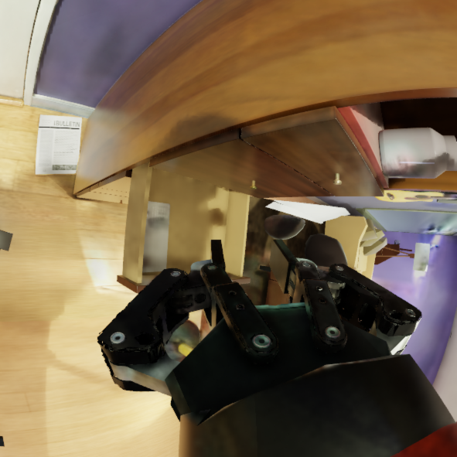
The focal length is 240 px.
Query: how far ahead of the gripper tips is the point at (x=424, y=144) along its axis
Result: 124 mm
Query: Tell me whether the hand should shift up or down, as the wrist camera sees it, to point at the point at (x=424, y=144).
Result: up
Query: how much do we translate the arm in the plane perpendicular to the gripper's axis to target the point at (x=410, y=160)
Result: right by 298 mm; up by 84 mm
